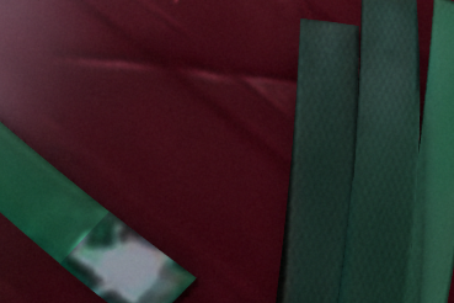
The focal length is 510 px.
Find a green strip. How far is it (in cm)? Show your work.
Location: (319, 185)
Opposite edges: (288, 197), (350, 202)
Size in the image = sqrt((350 - 288)^2 + (202 - 197)^2) = 62 px
True size ≈ 1.6 cm
Distance from the camera = focal length * true size / size in the image = 510 * 1.6 / 62 = 13.2 cm
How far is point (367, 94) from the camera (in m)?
0.128
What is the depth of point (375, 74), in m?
0.129
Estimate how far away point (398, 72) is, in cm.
12.9
